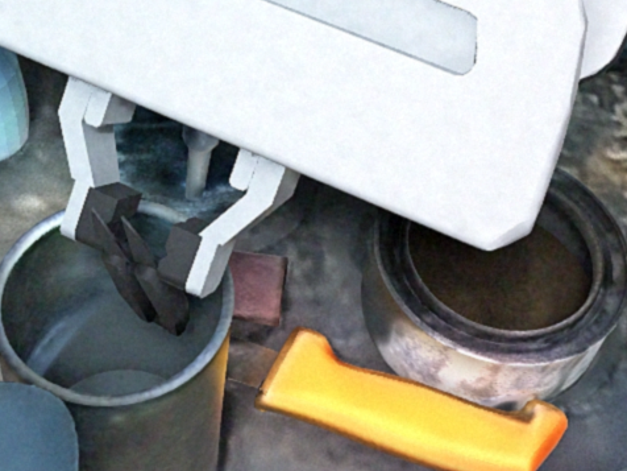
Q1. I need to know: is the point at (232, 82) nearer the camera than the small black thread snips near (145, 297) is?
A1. yep

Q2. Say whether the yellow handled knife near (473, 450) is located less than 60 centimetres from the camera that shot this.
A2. yep

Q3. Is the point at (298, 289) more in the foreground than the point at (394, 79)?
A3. nope

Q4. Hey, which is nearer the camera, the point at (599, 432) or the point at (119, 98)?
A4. the point at (119, 98)

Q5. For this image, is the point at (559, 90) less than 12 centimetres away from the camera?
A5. nope

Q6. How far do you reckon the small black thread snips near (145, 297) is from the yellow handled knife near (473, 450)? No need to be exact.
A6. 16 centimetres

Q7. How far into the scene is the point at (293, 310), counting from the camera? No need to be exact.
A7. 49 centimetres

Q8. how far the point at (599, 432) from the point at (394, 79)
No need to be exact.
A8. 24 centimetres

